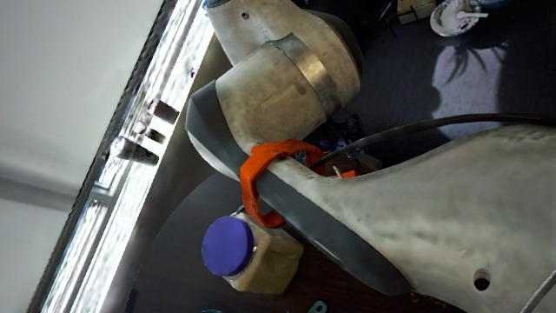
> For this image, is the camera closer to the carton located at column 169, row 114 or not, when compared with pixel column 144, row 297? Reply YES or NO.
NO
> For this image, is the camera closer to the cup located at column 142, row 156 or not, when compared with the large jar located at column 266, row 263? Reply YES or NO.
NO
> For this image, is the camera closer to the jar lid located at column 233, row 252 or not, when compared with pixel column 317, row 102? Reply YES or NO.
NO
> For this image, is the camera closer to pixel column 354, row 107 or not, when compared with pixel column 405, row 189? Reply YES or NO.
NO
